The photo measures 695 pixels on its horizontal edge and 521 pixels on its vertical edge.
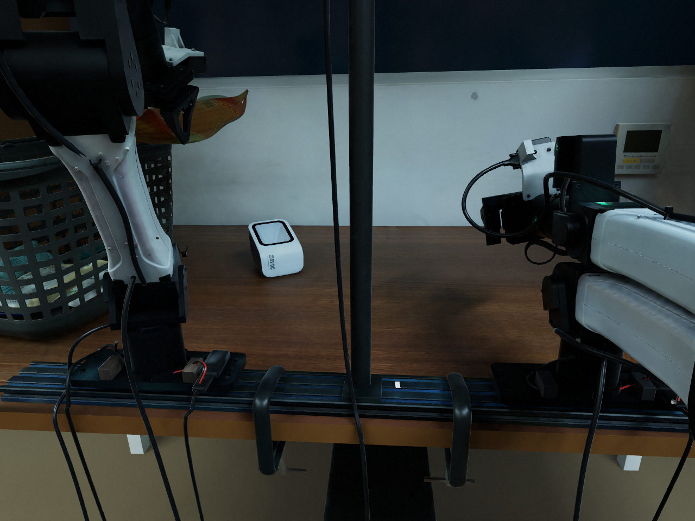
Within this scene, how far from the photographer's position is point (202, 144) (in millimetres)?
1256

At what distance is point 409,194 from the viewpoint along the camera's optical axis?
125.4 centimetres

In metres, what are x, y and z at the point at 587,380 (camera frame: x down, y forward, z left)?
(0.128, 0.503, -0.255)

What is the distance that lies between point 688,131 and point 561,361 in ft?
3.116

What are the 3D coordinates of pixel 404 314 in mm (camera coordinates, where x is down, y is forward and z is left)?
(90, 791, -96)

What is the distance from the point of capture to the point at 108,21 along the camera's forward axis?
0.331 meters

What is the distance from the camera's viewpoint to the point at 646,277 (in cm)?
37.6

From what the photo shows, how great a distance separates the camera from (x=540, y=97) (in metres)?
1.145

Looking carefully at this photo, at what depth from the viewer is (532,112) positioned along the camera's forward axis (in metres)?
1.158

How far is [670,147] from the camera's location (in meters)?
1.158

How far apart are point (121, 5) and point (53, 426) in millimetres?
488

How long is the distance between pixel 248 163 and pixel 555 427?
0.994 meters

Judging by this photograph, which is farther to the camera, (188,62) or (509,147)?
(509,147)

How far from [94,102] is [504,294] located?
2.346 ft

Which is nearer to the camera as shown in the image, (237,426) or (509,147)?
(237,426)

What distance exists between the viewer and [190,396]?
22.02 inches

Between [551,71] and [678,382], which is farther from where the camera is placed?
[551,71]
